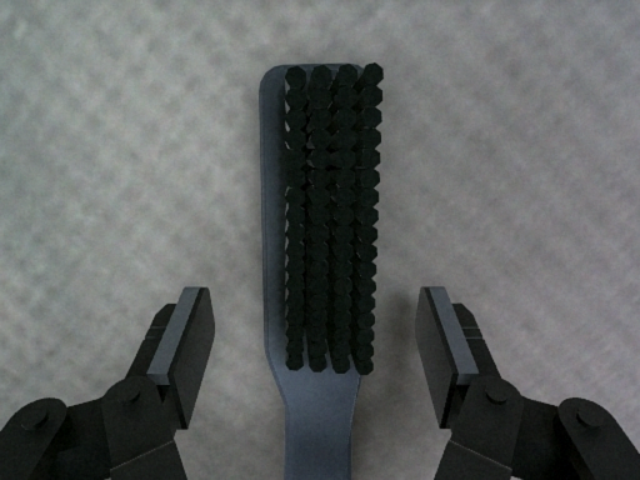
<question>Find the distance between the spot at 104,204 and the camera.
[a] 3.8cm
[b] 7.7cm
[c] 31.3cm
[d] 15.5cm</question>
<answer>d</answer>
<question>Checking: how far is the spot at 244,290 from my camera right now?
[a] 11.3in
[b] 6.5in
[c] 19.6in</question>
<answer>b</answer>
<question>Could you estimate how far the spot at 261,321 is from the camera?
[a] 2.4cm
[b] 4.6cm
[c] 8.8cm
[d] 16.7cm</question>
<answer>d</answer>
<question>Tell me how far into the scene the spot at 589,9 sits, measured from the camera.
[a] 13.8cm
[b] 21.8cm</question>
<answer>a</answer>
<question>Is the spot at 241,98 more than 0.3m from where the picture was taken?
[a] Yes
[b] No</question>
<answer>b</answer>
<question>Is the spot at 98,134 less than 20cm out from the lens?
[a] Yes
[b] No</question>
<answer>a</answer>
